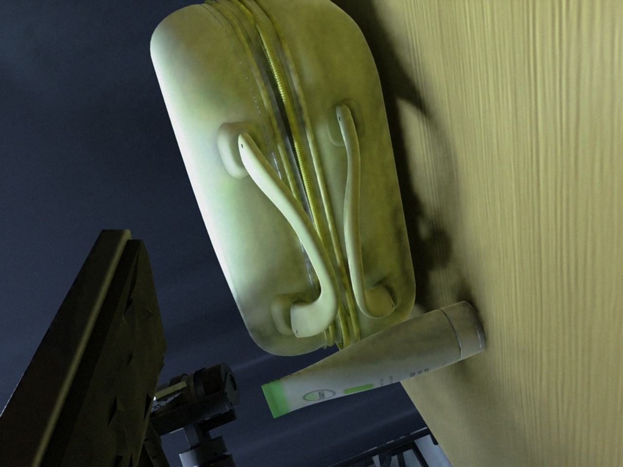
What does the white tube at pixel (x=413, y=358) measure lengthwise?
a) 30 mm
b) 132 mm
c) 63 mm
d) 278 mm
b) 132 mm
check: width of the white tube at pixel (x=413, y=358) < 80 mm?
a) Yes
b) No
a) Yes
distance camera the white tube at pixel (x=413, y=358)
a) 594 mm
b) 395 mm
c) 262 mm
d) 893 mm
b) 395 mm
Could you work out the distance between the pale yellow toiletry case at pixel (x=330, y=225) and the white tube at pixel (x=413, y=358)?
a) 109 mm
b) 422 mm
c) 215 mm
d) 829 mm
a) 109 mm
